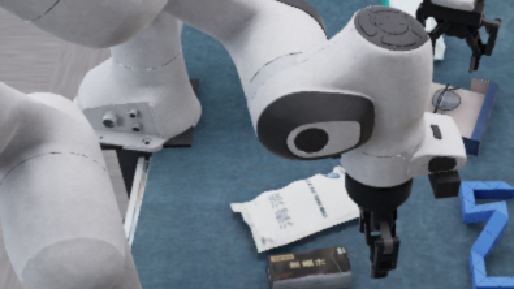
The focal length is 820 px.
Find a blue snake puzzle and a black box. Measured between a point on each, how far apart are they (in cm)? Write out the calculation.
Blue snake puzzle: pixel (488, 241), depth ~ 118.5 cm
Black box: pixel (329, 267), depth ~ 115.3 cm
Gap across the image ~ 23.2 cm
Depth gap = 118.5 - 115.3 = 3.2 cm
Distance = sqrt(gap across the image**2 + depth gap**2) = sqrt(23.2**2 + 3.2**2) = 23.4 cm
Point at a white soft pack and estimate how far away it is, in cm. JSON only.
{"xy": [325, 210], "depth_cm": 124.2}
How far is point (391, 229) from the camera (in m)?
0.932
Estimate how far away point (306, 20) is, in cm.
80.5
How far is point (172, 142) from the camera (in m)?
1.360
